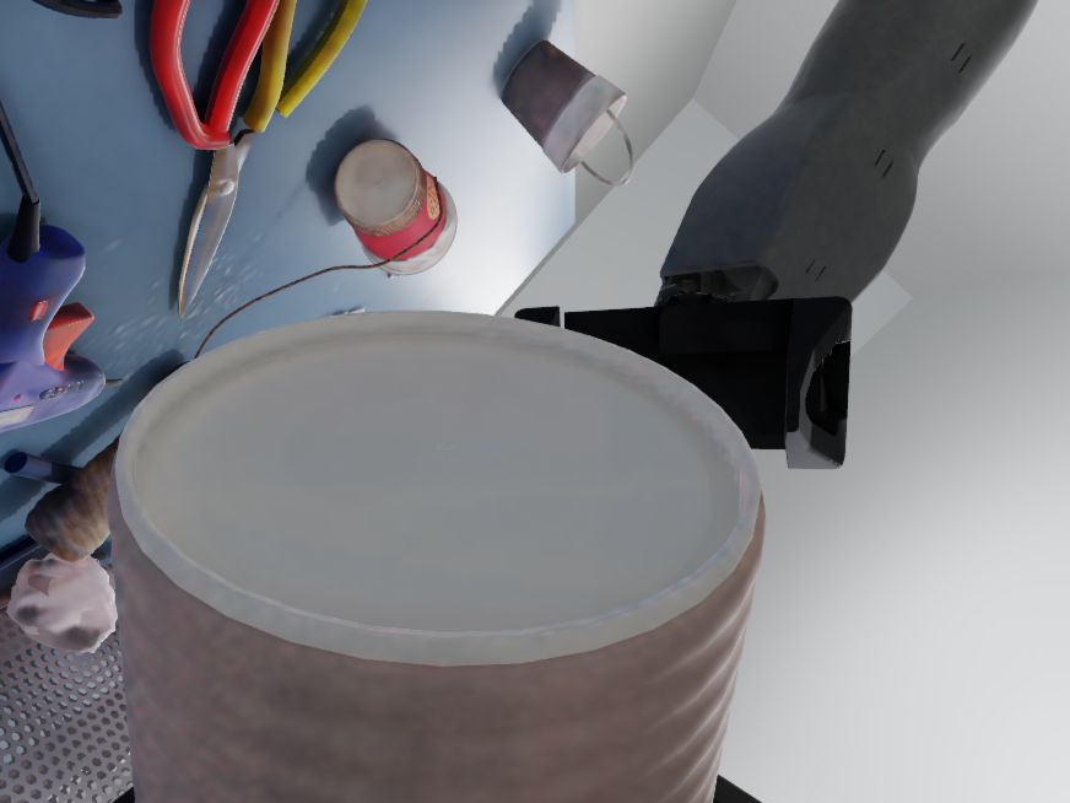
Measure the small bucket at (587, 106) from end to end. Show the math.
Real size ≈ 11.8 cm
Endpoints: (508, 76), (634, 160)
Apparent size = √((634 - 508)² + (160 - 76)²) = 151 px
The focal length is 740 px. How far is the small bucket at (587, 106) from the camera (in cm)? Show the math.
Distance from the camera = focal length · real size / apparent size = 740 · 11.8 / 151 = 57.8 cm
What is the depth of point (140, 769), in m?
0.07
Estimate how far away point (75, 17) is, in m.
0.24
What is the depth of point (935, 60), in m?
0.42
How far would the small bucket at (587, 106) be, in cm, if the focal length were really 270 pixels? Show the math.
Distance from the camera = focal length · real size / apparent size = 270 · 11.8 / 151 = 21.1 cm
